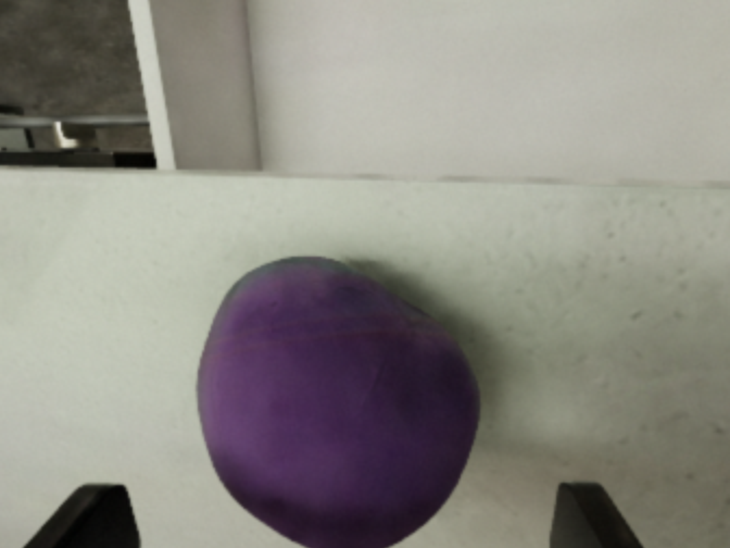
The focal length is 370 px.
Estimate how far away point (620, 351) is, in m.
0.115
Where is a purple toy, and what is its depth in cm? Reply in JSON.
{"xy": [324, 464], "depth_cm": 8.1}
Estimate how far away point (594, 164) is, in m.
0.241
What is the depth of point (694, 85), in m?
0.217
